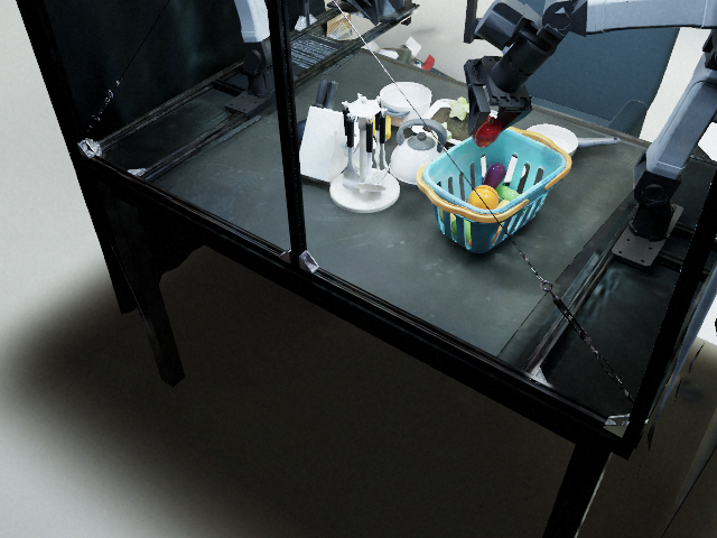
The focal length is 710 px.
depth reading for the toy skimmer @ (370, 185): 1.34 m
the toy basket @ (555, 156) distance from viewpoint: 1.29 m
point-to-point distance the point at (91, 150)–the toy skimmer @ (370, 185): 0.61 m
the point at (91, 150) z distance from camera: 1.49 m
